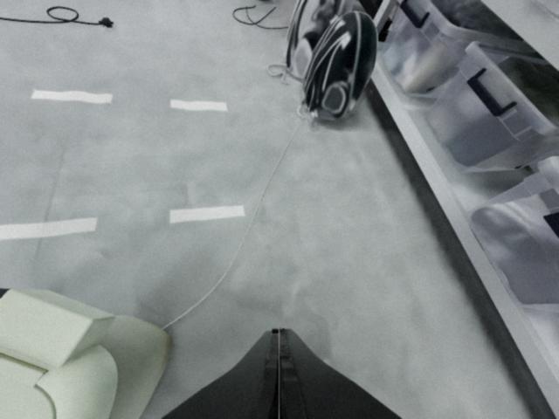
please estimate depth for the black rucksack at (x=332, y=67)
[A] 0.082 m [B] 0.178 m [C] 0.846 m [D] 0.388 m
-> C
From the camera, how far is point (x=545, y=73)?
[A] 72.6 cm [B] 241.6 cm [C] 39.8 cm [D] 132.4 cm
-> A
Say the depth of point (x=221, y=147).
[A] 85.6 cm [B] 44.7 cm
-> A
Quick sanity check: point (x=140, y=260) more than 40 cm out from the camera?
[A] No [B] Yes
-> B
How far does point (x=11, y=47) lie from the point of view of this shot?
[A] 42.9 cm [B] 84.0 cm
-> B
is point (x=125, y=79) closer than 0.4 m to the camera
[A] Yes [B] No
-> B
